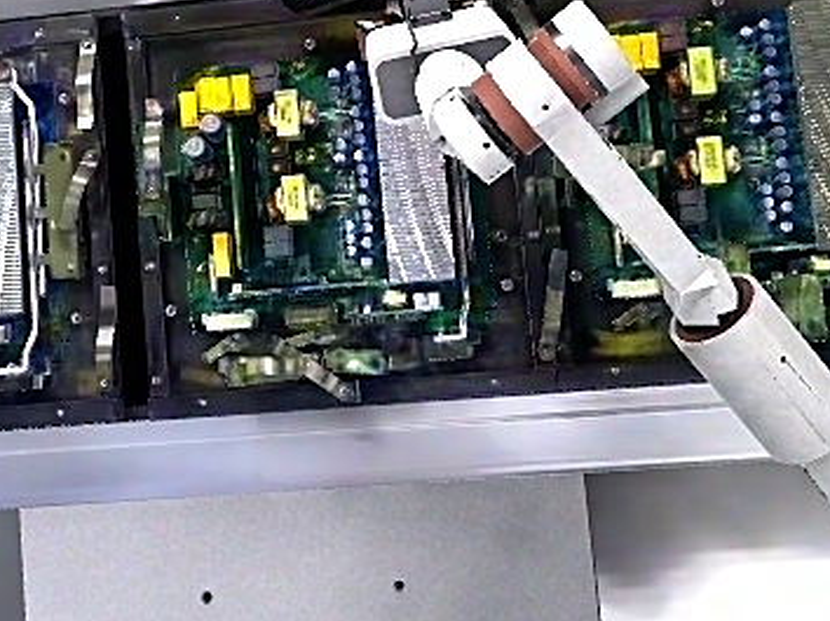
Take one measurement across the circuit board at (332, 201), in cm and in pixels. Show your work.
True size ≈ 22.3 cm
Opposite edges: (185, 213), (482, 190)
Size in pixels = √((482 - 185)² + (213 - 190)²) = 298 px
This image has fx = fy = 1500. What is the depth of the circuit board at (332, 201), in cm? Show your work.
Depth = focal length × true size / size in pixels = 1500 × 22.3 / 298 = 112.2 cm
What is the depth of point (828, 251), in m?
1.070
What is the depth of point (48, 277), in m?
1.149
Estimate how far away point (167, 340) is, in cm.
112.9
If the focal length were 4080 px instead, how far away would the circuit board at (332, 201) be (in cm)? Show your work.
Depth = focal length × true size / size in pixels = 4080 × 22.3 / 298 = 305.3 cm
